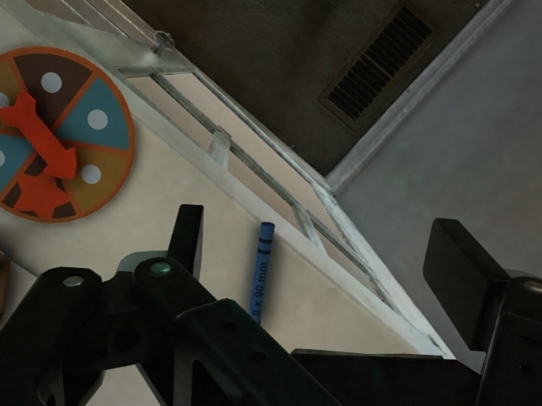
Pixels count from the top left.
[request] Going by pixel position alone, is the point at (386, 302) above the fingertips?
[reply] no
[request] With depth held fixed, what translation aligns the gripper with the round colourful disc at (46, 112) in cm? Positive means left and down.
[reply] [12.9, -1.0]
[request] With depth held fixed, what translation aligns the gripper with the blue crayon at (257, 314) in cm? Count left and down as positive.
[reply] [1.3, 10.4]
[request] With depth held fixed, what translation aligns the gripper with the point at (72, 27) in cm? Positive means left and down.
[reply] [16.5, -3.9]
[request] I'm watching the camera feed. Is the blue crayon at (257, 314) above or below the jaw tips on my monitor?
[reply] below
